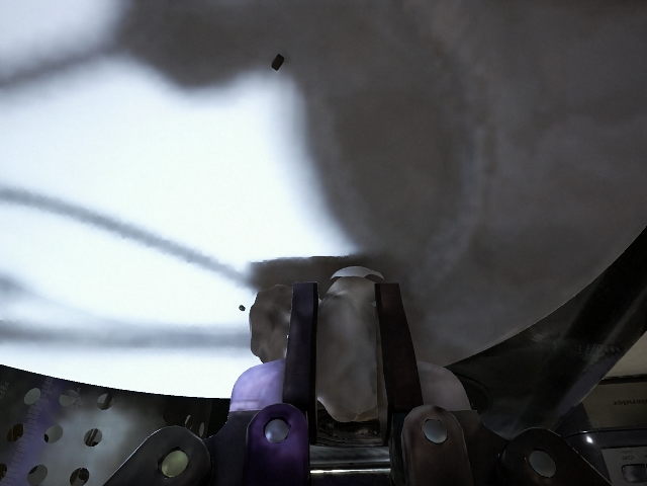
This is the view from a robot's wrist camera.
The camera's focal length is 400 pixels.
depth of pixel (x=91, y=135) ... 8.8 cm
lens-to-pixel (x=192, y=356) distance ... 16.9 cm
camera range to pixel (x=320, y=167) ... 9.5 cm
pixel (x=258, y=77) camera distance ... 7.8 cm
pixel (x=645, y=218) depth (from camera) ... 8.7 cm
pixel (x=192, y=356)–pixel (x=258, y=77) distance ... 12.8 cm
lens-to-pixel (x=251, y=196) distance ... 10.3 cm
